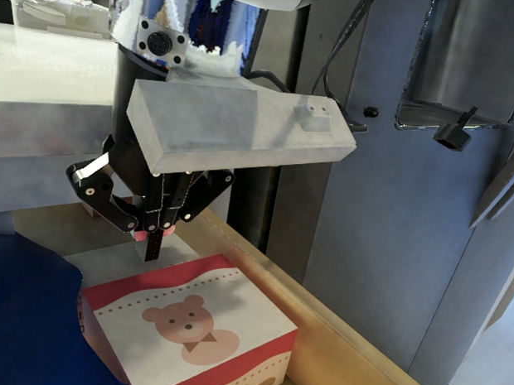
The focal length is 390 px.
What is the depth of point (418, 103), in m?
0.59
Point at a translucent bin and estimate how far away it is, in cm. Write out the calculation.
Pixel: (87, 21)
Opposite edges: (55, 33), (61, 1)
Apparent size = √((61 − 55)² + (33 − 1)²) = 33 px
Real size ≈ 4.6 cm
Distance = focal length × real size ÷ apparent size = 390 × 4.6 ÷ 33 = 54.4 cm
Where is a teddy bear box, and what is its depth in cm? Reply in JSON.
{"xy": [186, 328], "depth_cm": 28.8}
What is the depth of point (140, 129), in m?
0.17
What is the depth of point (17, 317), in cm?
27.0
